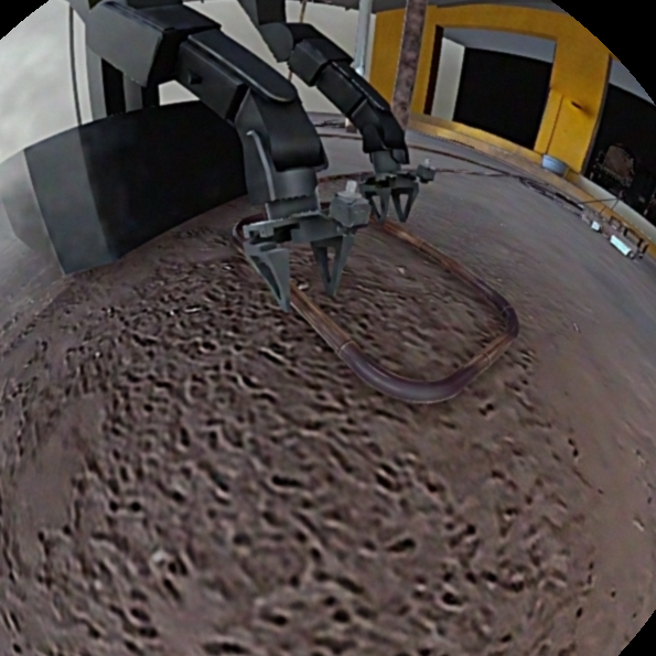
Question: i need the depth for the post at pixel (407, 74)
Measure in cm. Digits only.
Answer: 60.1

Question: what is distance between the post at pixel (407, 74) and the point at (275, 282)
Measure in cm. Digits only.
Answer: 75.6

Question: Roughly how far is the point at (373, 373) from the point at (380, 222) in the actual scene (cm)? Digits only.
Answer: 37.1

Question: Distance of the point at (380, 222) from camera < 25 centimetres?
Answer: Nope

